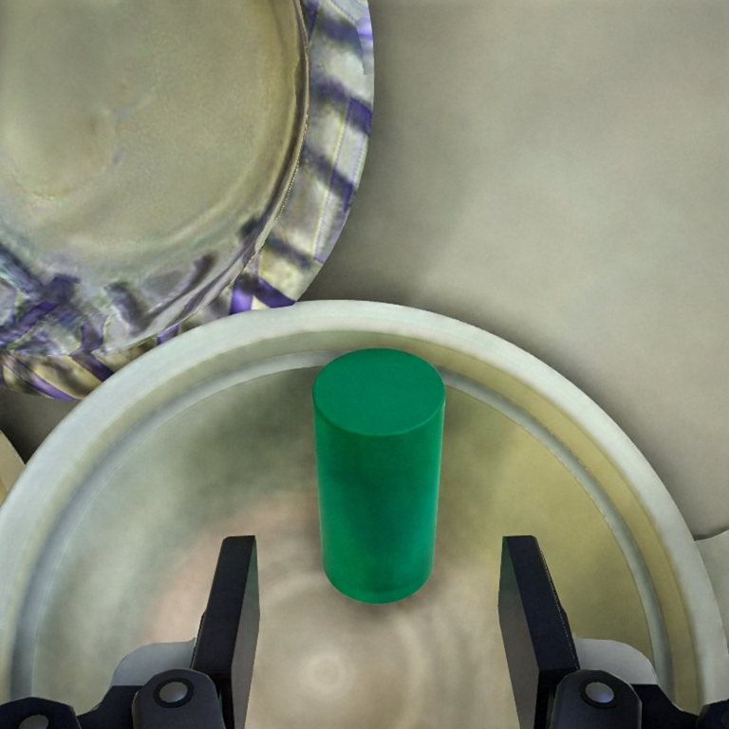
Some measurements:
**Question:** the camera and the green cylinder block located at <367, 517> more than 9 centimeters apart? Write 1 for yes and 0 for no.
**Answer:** 1

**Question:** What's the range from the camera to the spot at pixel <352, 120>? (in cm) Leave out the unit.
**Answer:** 18.3

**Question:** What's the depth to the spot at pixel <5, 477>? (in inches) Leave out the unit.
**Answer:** 9.6

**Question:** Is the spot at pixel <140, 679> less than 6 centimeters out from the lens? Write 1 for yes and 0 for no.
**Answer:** 0

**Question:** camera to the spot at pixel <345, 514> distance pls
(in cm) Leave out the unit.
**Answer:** 19.8

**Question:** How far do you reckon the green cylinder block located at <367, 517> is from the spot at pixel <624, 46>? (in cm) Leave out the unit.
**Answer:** 12.5

